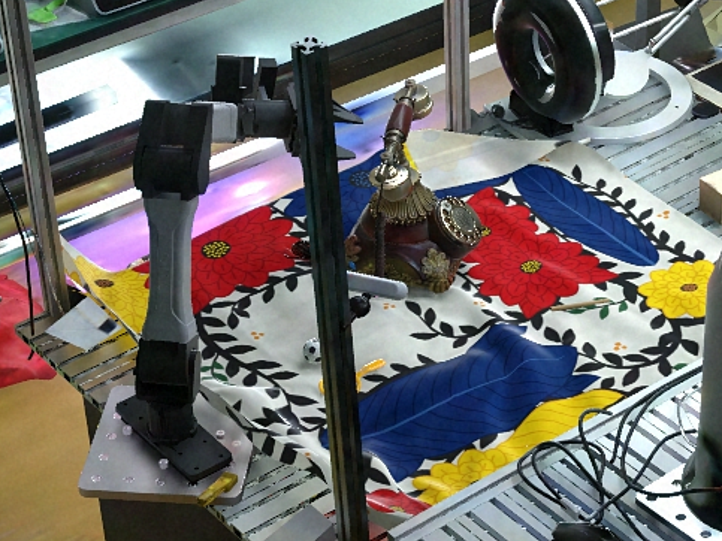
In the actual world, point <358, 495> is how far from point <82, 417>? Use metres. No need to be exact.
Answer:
1.7 m
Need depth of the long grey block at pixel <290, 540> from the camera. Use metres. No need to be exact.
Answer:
3.0 m
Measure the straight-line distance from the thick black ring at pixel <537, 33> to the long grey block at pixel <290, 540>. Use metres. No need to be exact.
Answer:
1.2 m
